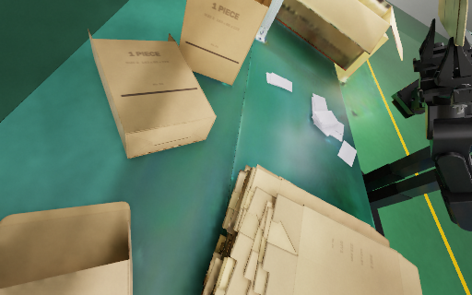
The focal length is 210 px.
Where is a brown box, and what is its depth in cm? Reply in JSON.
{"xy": [140, 93], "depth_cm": 36.9}
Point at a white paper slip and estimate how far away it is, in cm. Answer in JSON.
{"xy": [324, 118], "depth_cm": 66.0}
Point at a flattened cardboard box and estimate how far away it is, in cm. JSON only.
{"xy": [253, 254], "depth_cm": 30.7}
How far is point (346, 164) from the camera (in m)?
0.622
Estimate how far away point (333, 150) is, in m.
0.633
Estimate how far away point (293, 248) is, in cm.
32.9
